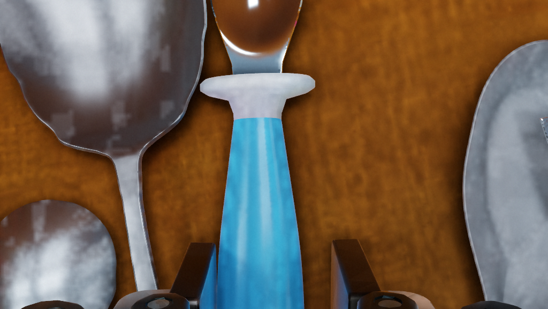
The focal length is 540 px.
How far is the blue handled utensil at pixel (260, 45) from where the picture was taken in m? Return JSON. Answer: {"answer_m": 0.158}
How far from the camera would you say the spot at (129, 146) is in m? Return JSON. Answer: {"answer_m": 0.152}
From this vantage point, how far off is the spot at (311, 193) in m? Return JSON. Answer: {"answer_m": 0.161}
